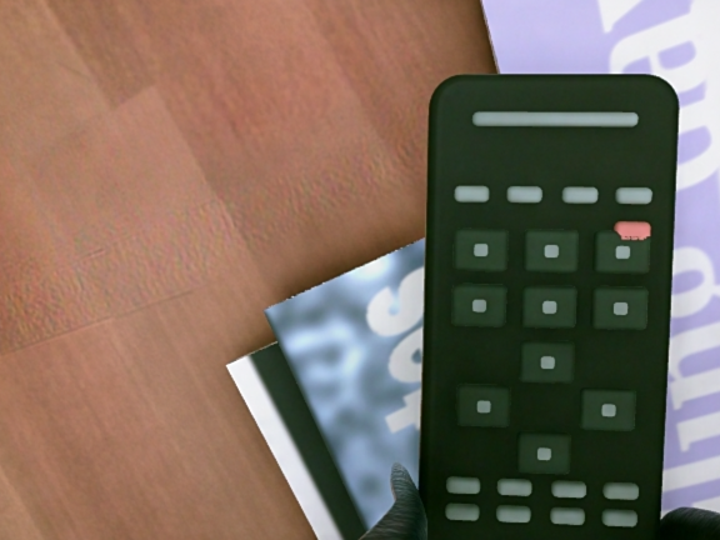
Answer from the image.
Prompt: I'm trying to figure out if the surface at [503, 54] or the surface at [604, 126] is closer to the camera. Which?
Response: The surface at [604, 126], it seems.

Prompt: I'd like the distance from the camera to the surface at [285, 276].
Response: Looks like 20.4cm.

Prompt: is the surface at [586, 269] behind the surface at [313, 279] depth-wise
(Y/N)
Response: N.

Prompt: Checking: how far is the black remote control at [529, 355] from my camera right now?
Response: The camera is 13.8cm from the black remote control at [529, 355].

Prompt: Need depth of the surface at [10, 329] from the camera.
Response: Roughly 21.0cm from the viewpoint.

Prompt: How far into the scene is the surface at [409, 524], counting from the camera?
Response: Roughly 10.4cm from the viewpoint.

